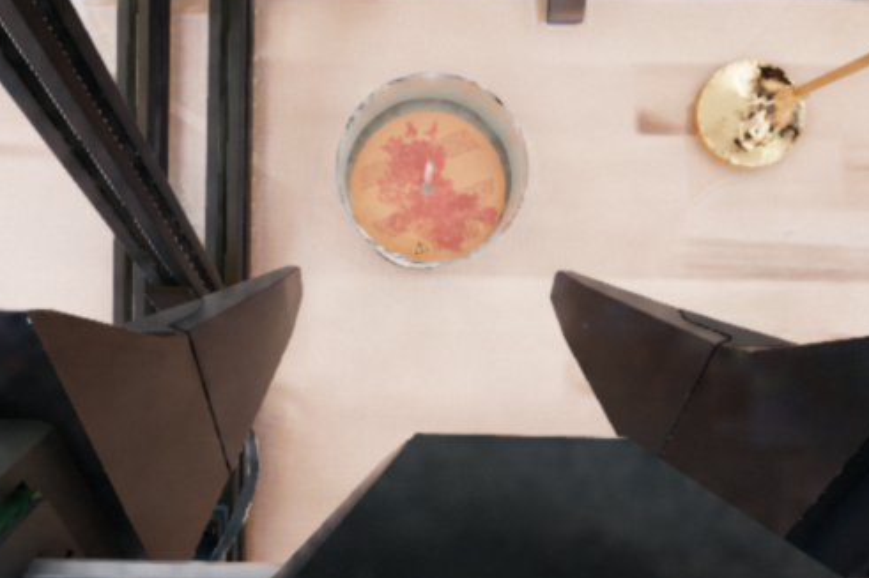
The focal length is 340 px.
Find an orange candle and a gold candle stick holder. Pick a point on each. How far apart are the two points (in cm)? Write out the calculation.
Orange candle: at (392, 103), depth ≈ 15.1 cm
Gold candle stick holder: at (747, 112), depth ≈ 20.7 cm
Offset across the image ≈ 21.5 cm
Depth offset = 20.7 - 15.1 = 5.6 cm
Total distance = sqrt(offset across the image^2 + depth offset^2) = sqrt(21.5^2 + 5.6^2) = 22.2 cm
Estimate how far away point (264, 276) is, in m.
0.094
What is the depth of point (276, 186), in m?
0.225
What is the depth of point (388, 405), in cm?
22.4
